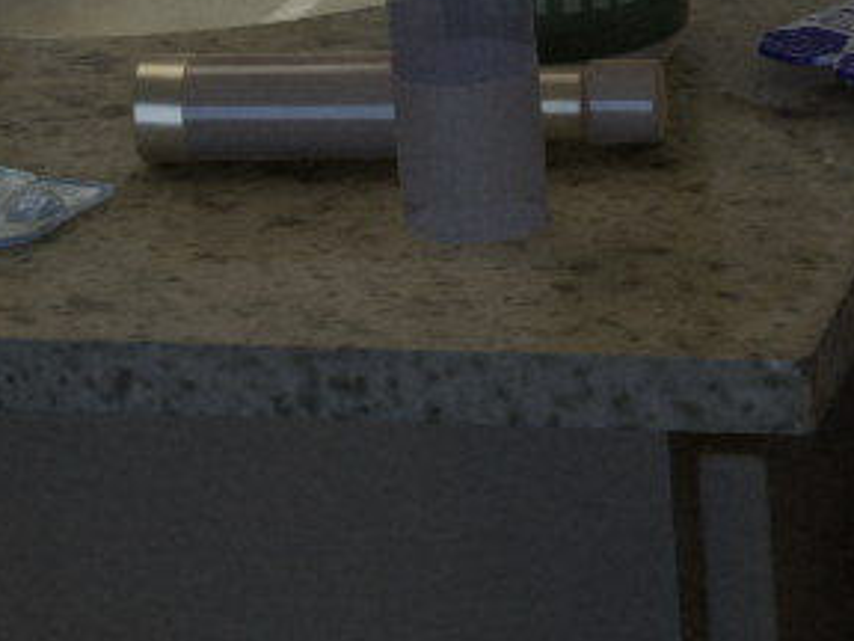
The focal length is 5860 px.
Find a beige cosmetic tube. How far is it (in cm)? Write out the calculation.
Position in the image: (247, 108)
Edges: (262, 54), (264, 160)
Apparent span = √((264 - 262)² + (160 - 54)²) = 106 px
Actual span ≈ 2.7 cm
Distance from the camera = focal length × actual span / apparent span = 5860 × 2.7 / 106 = 149.3 cm
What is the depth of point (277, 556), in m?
1.440
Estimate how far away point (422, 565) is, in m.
1.431
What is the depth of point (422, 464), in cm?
142.2
